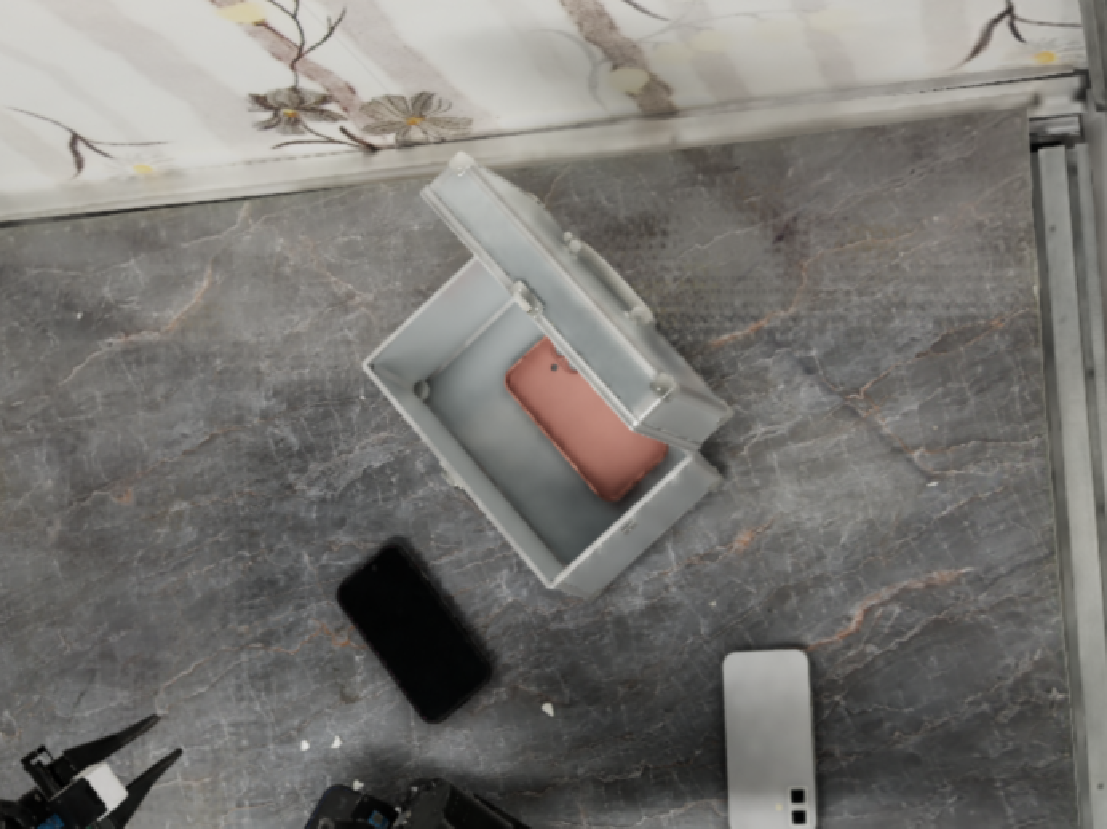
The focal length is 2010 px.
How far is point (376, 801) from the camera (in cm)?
147.8
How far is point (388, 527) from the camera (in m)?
1.750
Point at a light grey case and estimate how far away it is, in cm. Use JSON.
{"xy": [467, 395], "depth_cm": 174.8}
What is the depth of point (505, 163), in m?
1.808
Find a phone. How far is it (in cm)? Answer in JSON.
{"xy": [759, 678], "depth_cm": 161.8}
